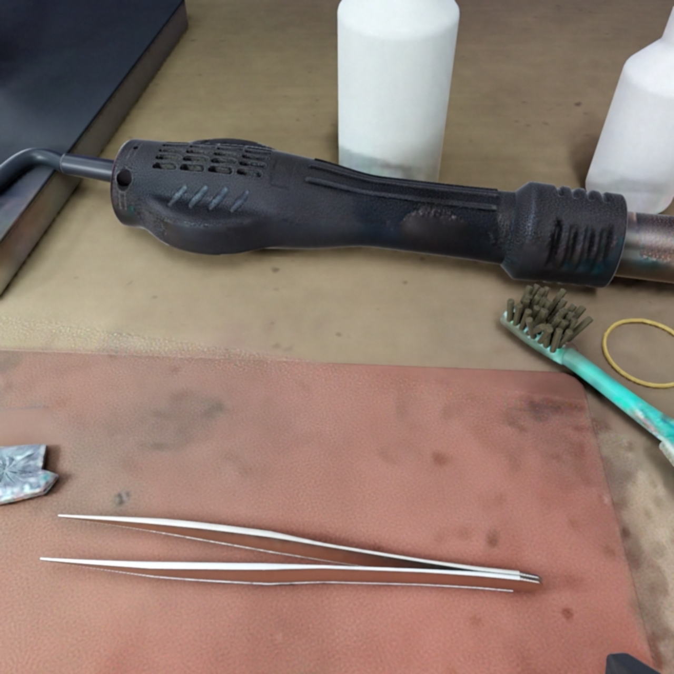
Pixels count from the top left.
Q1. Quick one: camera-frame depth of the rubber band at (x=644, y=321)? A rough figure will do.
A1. ~22 cm

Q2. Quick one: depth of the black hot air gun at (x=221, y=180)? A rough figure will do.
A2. ~22 cm

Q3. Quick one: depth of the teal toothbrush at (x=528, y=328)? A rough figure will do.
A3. ~20 cm

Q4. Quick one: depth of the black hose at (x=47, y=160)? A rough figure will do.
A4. ~25 cm

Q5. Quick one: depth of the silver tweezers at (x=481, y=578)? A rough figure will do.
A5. ~15 cm

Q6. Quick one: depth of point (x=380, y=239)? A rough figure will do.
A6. ~22 cm

